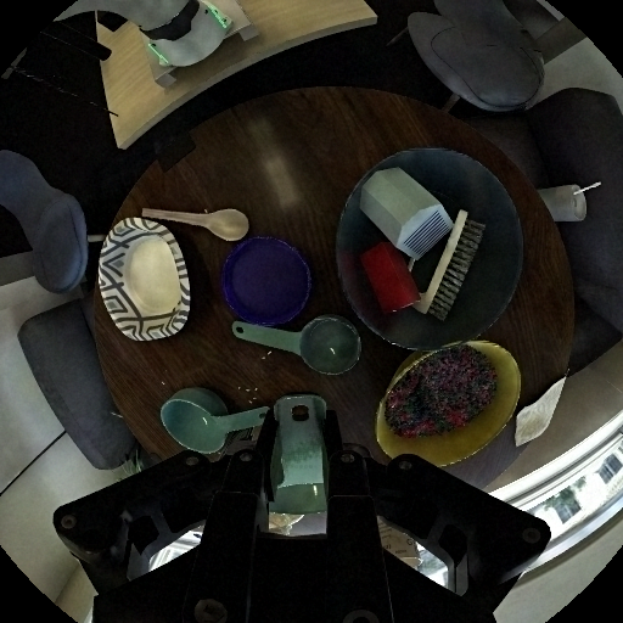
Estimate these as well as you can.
Which direction, left or right, aligns the end effector with the wooden spoon at (228, 225)?
A. left
B. right
Answer:
A
how far left or right do the fingers have to go to be in line with the blue lid at (262, 287)
A. right by 2 in
B. left by 2 in
Answer:
B
Measure how far the yellow bowl at (509, 375) is from the gripper's fingertips.
A. 5 in
B. 10 in
C. 35 in
D. 19 in
Answer:
B
